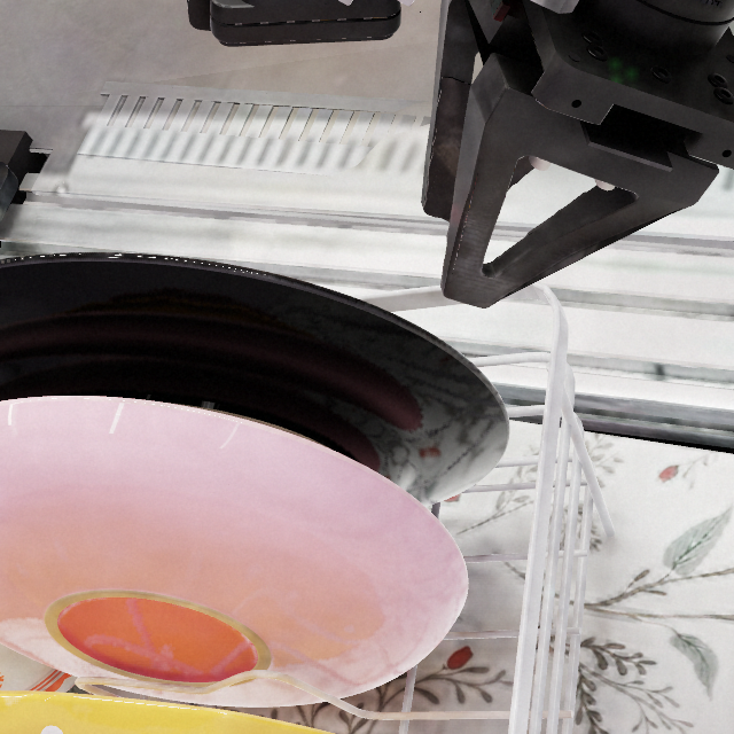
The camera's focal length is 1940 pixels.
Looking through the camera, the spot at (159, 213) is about nine hundred twenty-seven millimetres away.
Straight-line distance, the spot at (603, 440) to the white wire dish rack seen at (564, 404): one hundred four millimetres.
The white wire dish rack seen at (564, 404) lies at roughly six hundred forty-nine millimetres from the camera.
